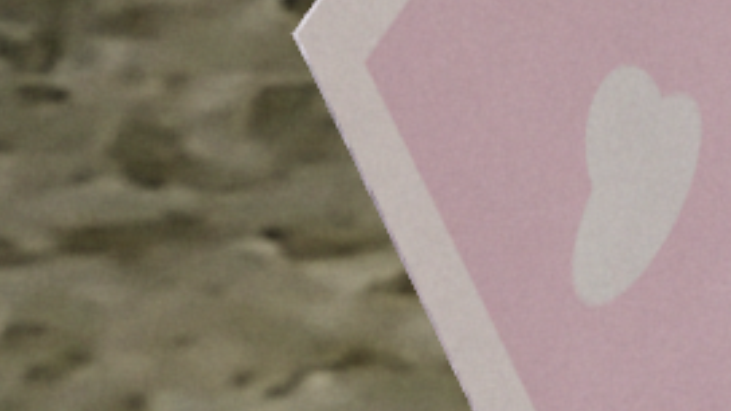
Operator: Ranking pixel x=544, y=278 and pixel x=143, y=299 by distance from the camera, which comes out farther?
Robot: pixel x=143, y=299
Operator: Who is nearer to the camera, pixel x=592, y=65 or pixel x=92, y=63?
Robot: pixel x=592, y=65
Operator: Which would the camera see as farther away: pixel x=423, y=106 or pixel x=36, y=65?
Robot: pixel x=36, y=65
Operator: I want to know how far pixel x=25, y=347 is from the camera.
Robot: 0.881 m
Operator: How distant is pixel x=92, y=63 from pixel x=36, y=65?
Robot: 0.008 m
